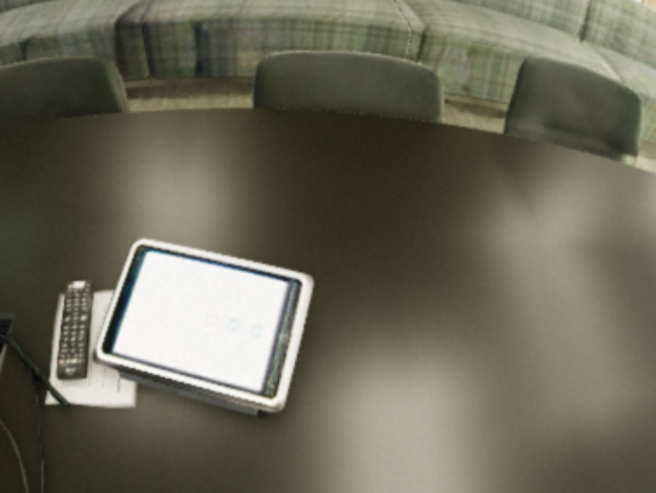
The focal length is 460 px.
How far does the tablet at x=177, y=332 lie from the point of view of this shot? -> From where the picture was taken, the tablet at x=177, y=332 is about 591 millimeters away.
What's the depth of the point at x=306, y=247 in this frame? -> In this image, the depth of the point at x=306, y=247 is roughly 773 millimeters.
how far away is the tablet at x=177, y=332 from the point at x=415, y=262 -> The estimated distance from the tablet at x=177, y=332 to the point at x=415, y=262 is 414 millimeters.
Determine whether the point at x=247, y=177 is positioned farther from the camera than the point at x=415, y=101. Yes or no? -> No
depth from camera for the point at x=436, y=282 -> From where the picture was taken, the point at x=436, y=282 is about 772 millimeters away.
